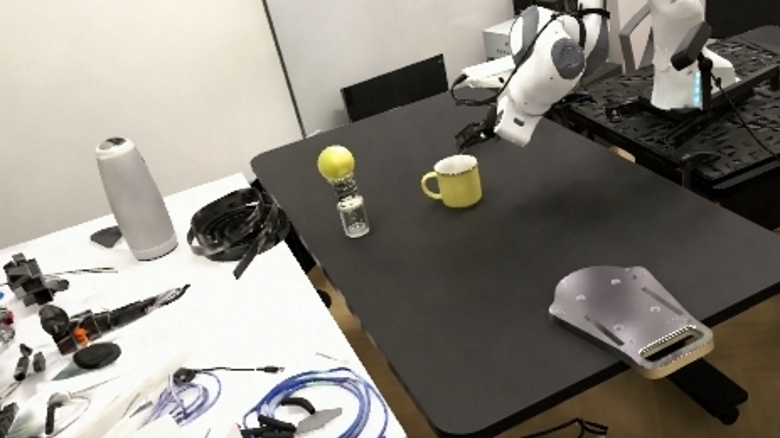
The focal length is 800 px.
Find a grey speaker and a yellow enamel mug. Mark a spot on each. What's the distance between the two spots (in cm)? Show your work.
Grey speaker: at (145, 206), depth ~ 171.5 cm
Yellow enamel mug: at (455, 181), depth ~ 165.1 cm
Offset in the image plane ~ 66.5 cm
Depth offset = 171.5 - 165.1 = 6.4 cm
Distance = sqrt(offset in the image plane**2 + depth offset**2) = sqrt(66.5**2 + 6.4**2) = 66.8 cm
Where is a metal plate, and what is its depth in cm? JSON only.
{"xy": [615, 325], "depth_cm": 122.8}
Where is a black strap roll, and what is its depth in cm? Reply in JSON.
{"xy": [226, 224], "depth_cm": 180.8}
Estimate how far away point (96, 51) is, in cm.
248.6
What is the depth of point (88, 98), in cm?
251.1
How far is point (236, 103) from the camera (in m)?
2.803
